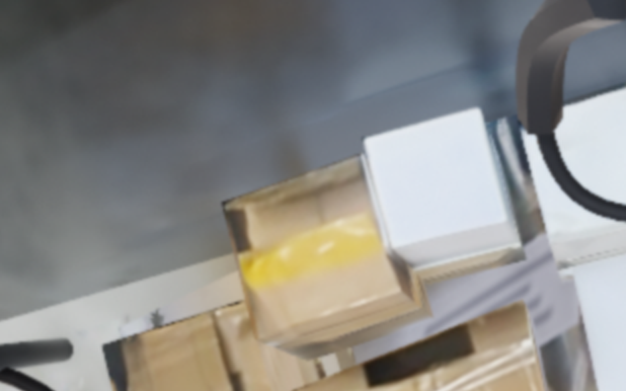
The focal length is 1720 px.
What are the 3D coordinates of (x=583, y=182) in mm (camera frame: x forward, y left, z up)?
(1168, -182, 9)

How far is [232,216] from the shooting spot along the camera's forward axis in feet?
4.03

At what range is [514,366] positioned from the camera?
123.6 cm

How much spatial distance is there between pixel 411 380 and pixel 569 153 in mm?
205

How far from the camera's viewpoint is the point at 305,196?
4.004 feet

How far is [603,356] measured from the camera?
128.9cm

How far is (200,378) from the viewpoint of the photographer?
1394 mm

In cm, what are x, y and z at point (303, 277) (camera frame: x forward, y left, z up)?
(121.1, 0.7, -5.7)

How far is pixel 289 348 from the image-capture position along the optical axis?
1304 mm

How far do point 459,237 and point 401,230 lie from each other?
0.04 m

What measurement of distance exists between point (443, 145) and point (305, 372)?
417 mm

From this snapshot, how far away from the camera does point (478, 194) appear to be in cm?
118.7

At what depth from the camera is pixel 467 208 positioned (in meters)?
1.19

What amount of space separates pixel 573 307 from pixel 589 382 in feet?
0.20
